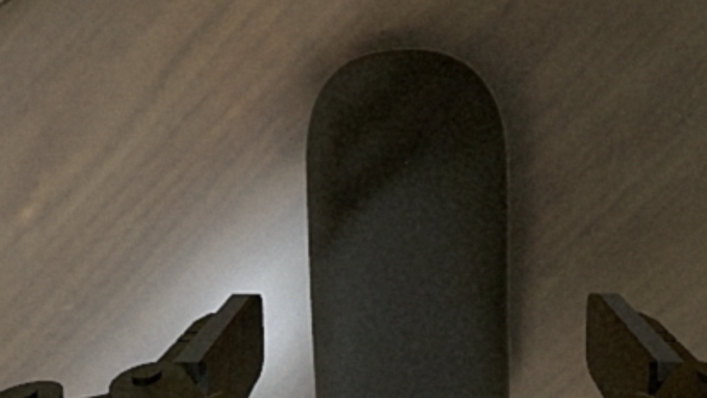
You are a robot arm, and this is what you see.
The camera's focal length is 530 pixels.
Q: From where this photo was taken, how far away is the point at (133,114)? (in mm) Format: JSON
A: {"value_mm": 210}
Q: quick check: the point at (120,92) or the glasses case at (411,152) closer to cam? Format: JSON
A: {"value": "glasses case at (411,152)"}
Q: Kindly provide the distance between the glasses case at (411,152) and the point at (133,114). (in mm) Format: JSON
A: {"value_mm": 111}
